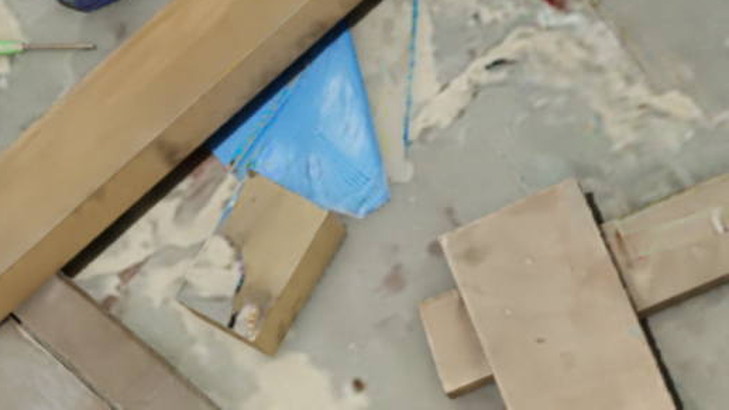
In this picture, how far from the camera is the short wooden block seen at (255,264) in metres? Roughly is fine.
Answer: 1.4 m
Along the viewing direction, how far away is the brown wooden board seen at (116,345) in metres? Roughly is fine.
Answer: 1.4 m
